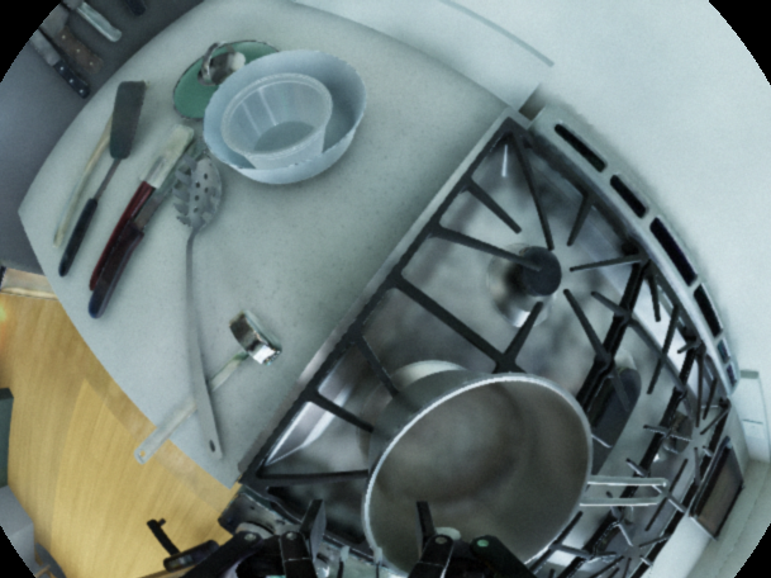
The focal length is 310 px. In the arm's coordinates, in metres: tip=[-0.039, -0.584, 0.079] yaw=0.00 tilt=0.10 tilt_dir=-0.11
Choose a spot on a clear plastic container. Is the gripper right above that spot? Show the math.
Clear plastic container: at (300, 109)
Spot straight below the gripper: (369, 502)
Gap right in the image: about -0.078 m
Gap up in the image: about 0.362 m
Image right, in the arm's axes = (cos(yaw), sin(yaw)) = (cos(0.00), sin(0.00)) = (1.000, 0.000)
Image up, in the arm's axes = (-sin(yaw), cos(yaw)) = (0.000, 1.000)
Move = gap right * image right + gap up * image up = -0.078 * (1.000, 0.000) + 0.362 * (0.000, 1.000) = (-0.078, 0.362) m
New position = tip + move = (-0.039, -0.584) + (-0.078, 0.362) = (-0.117, -0.222) m
Distance to move = sqrt((-0.078)^2 + 0.362^2) = 0.370 m
Lined up (within 0.02 m)? 0.370 >= 0.02, so no
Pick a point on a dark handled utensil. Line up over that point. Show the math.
Dark handled utensil: at (110, 274)
Spot straight below the gripper: (369, 502)
Gap right in the image: about -0.315 m
Gap up in the image: about 0.168 m
Image right, in the arm's axes = (cos(yaw), sin(yaw)) = (cos(0.00), sin(0.00)) = (1.000, 0.000)
Image up, in the arm's axes = (-sin(yaw), cos(yaw)) = (0.000, 1.000)
Move = gap right * image right + gap up * image up = -0.315 * (1.000, 0.000) + 0.168 * (0.000, 1.000) = (-0.315, 0.168) m
New position = tip + move = (-0.039, -0.584) + (-0.315, 0.168) = (-0.354, -0.416) m
Distance to move = sqrt((-0.315)^2 + 0.168^2) = 0.357 m
Lined up before the move (within 0.02 m)? 0.357 >= 0.02, so no
